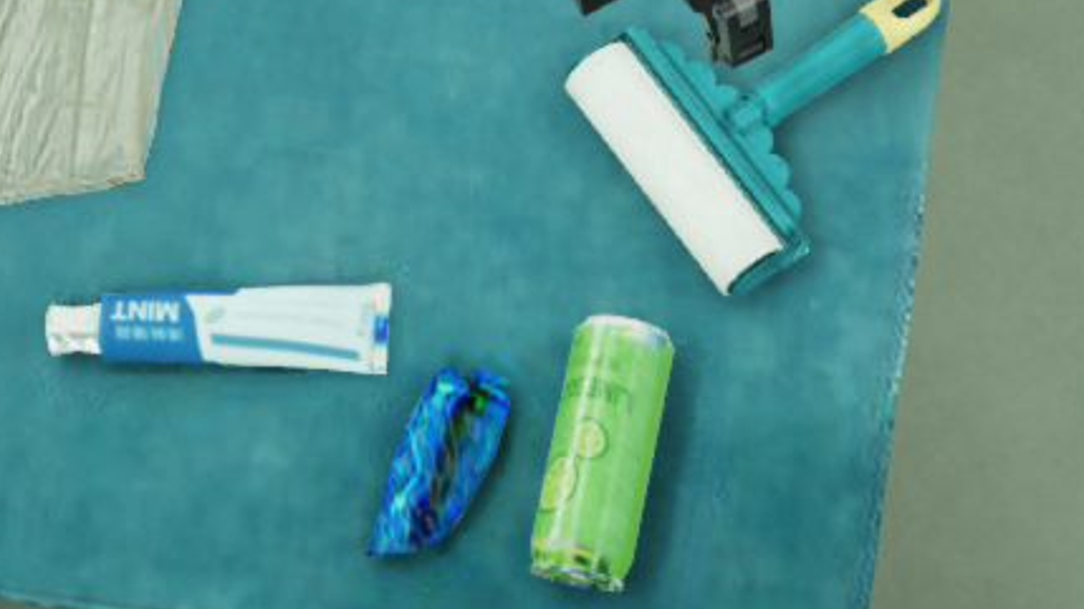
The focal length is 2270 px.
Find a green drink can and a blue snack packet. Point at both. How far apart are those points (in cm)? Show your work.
Green drink can: pixel (579, 466), depth ≈ 125.5 cm
Blue snack packet: pixel (425, 488), depth ≈ 129.7 cm
Difference in the image plane ≈ 8.8 cm
Depth difference = 129.7 - 125.5 = 4.2 cm
Distance = √(difference in the image plane² + depth difference²) = √(8.8² + 4.2²) = 9.8 cm
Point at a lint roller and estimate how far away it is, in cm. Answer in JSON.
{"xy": [670, 114], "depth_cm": 132.8}
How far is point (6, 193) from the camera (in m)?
1.39
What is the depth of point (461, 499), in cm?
129.7
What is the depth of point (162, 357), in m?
1.33
